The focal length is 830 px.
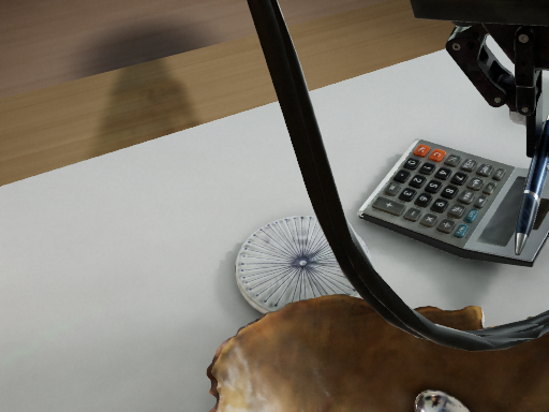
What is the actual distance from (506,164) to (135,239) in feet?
1.009

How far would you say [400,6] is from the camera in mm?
2276

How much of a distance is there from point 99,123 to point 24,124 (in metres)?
0.187

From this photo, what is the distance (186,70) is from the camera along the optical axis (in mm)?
2130

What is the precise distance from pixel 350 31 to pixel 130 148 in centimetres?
154.6

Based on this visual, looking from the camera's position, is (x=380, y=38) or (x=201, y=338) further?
(x=380, y=38)

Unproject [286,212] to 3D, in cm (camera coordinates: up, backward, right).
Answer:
(-0.6, -67.9, 1.0)

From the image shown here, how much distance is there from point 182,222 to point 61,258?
3.95 inches

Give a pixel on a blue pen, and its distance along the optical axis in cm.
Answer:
(540,174), 55.9 cm

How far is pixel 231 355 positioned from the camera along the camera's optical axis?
52.3 centimetres

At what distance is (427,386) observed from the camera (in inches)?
20.84

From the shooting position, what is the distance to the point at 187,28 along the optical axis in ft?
7.464

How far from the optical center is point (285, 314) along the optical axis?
0.547 metres

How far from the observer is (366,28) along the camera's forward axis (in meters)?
2.211

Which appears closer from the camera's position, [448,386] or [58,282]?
[448,386]

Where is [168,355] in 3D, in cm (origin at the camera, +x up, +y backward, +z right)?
(-10.5, -58.4, -7.4)

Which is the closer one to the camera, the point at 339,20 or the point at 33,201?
the point at 33,201

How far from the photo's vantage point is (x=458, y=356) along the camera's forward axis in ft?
1.734
